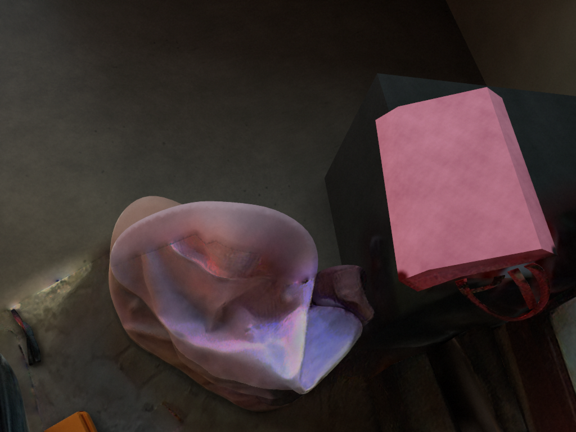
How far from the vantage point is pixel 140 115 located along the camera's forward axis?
1.322m

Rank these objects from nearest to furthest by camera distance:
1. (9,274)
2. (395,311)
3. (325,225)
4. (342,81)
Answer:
(395,311), (9,274), (325,225), (342,81)

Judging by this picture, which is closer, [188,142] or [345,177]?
[345,177]

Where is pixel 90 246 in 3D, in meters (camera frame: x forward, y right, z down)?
(1.083, -0.445, 0.069)

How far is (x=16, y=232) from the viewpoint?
1.060 m

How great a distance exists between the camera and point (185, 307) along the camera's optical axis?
0.807m

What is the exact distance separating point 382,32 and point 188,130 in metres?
0.924

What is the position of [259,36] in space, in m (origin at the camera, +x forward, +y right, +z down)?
(1.633, -0.096, -0.610)

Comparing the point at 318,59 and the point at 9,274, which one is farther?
the point at 318,59

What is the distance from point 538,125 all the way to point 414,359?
0.596m

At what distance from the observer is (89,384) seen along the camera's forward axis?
93.1cm

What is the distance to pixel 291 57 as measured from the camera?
161.3 cm

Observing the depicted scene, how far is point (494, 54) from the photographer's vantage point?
1.765 meters

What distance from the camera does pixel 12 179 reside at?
1.126m

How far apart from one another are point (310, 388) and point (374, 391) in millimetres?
369

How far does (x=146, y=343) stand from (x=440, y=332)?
2.046 feet

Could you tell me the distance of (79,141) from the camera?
1228mm
